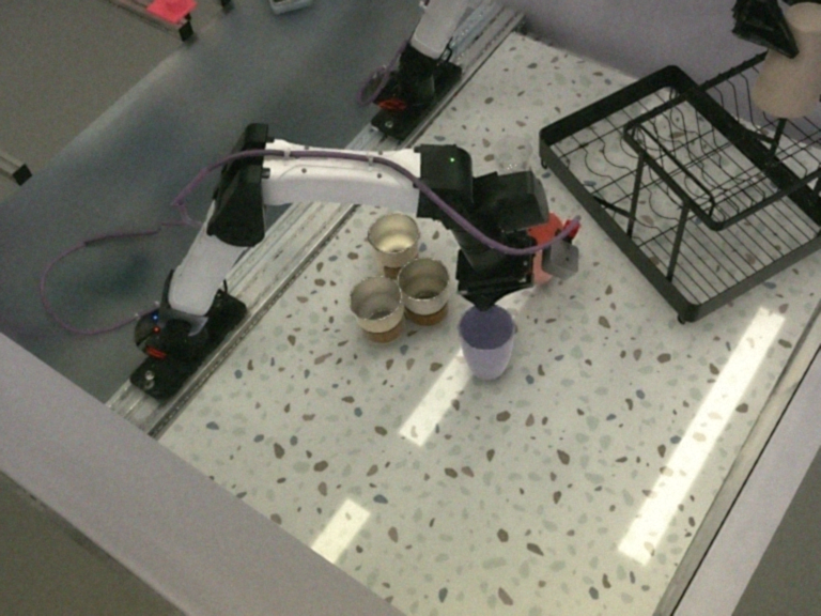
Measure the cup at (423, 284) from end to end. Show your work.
Real size ≈ 10.5 cm
Edge pixels: (423, 258), (423, 326)
Size in pixels = 326 − 258 = 68 px
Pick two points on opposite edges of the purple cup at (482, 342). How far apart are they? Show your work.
Real size ≈ 7.1 cm
Edge pixels: (461, 342), (512, 342)
Size in pixels = 512 − 461 = 51 px
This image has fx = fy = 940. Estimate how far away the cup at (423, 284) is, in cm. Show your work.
Depth = focal length × real size / size in pixels = 940 × 10.5 / 68 = 145.1 cm
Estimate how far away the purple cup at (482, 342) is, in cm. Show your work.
Depth = focal length × real size / size in pixels = 940 × 7.1 / 51 = 130.9 cm
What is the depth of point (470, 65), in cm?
173.7
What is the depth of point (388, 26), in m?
1.795
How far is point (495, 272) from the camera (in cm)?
119.9
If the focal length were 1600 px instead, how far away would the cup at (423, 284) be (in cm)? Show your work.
Depth = focal length × real size / size in pixels = 1600 × 10.5 / 68 = 247.1 cm
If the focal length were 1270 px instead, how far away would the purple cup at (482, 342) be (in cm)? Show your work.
Depth = focal length × real size / size in pixels = 1270 × 7.1 / 51 = 176.8 cm
